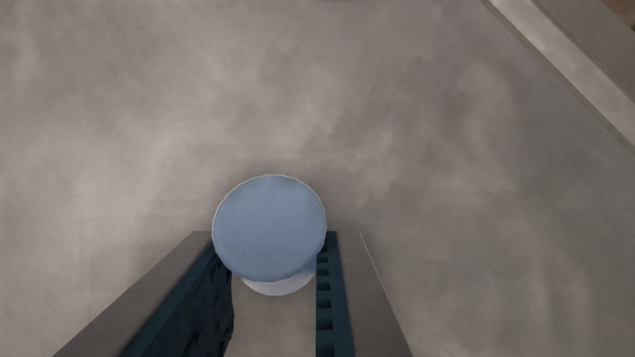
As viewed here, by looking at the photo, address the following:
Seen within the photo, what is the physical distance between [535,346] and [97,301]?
134 mm

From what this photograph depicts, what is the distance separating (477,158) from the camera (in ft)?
0.318

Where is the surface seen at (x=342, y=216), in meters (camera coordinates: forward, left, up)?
(0.097, -0.008, -0.012)

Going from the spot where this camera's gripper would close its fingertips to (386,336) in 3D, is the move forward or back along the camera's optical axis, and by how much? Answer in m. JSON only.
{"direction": "back", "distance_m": 0.033}

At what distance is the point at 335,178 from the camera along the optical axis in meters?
0.097

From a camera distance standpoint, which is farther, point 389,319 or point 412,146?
point 412,146

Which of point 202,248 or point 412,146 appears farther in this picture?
point 412,146

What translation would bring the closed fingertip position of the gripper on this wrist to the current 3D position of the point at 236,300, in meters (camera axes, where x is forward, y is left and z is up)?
(0.029, 0.016, -0.015)

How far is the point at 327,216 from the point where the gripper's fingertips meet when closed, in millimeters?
34

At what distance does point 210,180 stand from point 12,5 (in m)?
0.088

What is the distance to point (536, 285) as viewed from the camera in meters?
0.095

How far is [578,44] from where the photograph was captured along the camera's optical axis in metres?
0.095

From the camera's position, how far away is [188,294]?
4.5 centimetres

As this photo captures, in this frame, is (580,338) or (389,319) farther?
(580,338)

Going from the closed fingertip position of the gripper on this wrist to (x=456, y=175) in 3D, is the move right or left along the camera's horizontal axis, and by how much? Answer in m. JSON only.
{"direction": "right", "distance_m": 0.052}

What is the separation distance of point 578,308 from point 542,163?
0.147 ft

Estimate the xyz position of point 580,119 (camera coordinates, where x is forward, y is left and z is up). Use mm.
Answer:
(97, -81, 18)

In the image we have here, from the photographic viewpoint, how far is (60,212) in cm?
9.8

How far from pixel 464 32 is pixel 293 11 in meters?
0.055

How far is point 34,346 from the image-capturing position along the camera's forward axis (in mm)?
96

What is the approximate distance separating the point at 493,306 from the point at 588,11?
9.4 cm

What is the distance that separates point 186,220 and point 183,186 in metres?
0.011

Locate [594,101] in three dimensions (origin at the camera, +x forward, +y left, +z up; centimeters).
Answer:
(9.7, -8.5, 2.4)

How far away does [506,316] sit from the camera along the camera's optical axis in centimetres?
9.4

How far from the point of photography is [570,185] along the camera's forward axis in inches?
3.78
